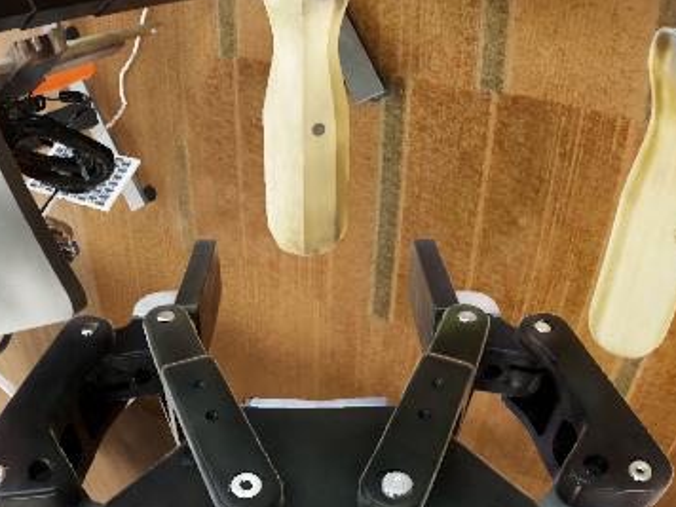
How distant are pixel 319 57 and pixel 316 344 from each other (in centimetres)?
132.6

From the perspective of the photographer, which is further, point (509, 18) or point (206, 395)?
point (509, 18)

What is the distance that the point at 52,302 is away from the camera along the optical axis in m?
0.392

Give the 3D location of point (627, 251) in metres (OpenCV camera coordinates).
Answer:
(0.104, 0.002, 0.182)

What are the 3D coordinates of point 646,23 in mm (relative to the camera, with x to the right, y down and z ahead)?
(534, -372, 784)

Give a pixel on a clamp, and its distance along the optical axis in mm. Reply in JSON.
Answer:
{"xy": [25, 65], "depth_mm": 347}

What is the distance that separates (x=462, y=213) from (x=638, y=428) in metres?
1.039

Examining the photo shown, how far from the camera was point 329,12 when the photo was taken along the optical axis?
0.635ft

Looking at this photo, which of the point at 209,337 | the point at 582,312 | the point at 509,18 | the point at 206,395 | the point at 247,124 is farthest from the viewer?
the point at 247,124

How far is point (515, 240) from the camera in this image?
1092mm

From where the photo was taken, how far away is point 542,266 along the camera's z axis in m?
1.093

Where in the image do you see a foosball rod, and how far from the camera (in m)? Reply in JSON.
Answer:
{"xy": [644, 255], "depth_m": 0.176}

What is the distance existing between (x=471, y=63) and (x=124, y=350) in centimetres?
95.9

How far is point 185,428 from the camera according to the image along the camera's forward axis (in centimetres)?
10.0

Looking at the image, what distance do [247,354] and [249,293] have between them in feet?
0.781

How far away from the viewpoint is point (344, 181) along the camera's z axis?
240 mm

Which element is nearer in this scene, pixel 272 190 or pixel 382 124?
pixel 272 190

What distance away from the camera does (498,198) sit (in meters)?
1.066

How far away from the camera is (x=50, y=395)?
0.107 m
